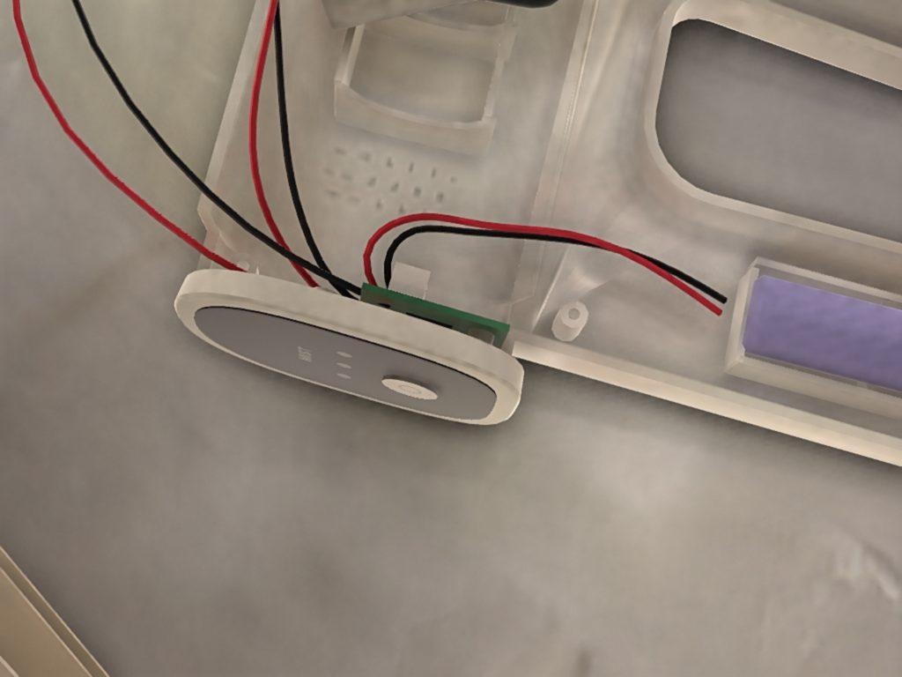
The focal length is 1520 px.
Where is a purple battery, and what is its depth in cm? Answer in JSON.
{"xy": [828, 321], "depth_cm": 26.7}
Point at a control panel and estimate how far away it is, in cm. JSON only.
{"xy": [401, 360], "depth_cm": 24.6}
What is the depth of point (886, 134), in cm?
30.1
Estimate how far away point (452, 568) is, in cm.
27.8
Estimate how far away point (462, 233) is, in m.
0.271
